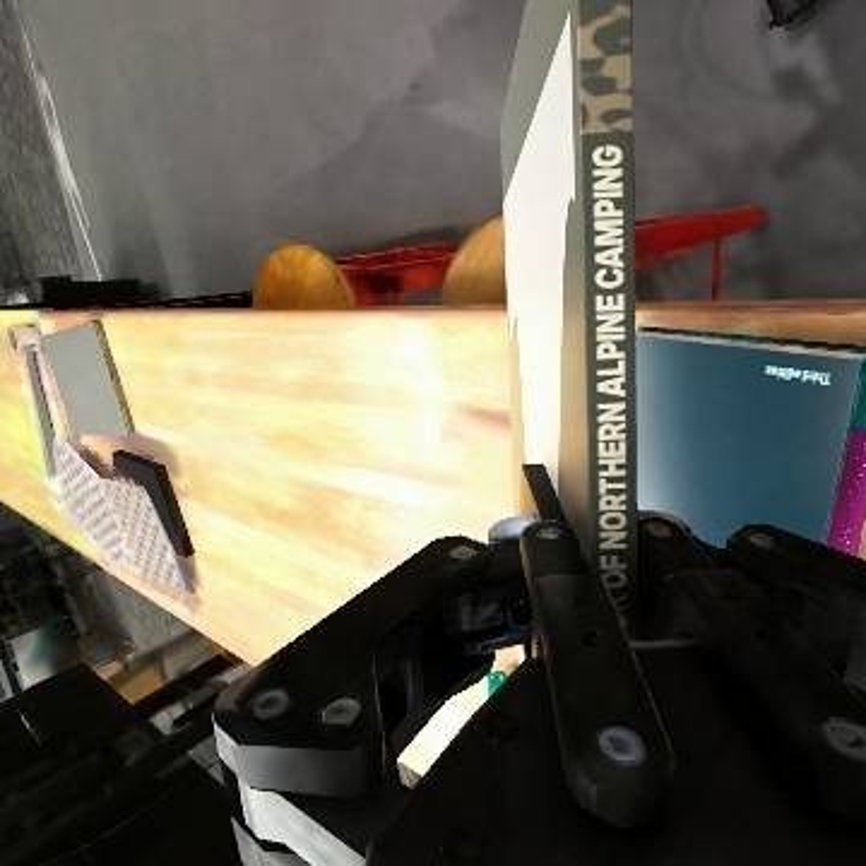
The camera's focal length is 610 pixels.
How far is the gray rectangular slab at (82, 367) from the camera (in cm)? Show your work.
Real span ~ 20.5 cm
Edge pixels: (70, 327), (104, 435)
Span in pixels = sqrt((104 - 70)**2 + (435 - 327)**2) = 113 px
Depth = focal length * real span / span in pixels = 610 * 20.5 / 113 = 110.7 cm
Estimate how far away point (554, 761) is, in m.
0.074
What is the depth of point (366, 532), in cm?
72.3
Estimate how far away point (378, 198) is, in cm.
183.5
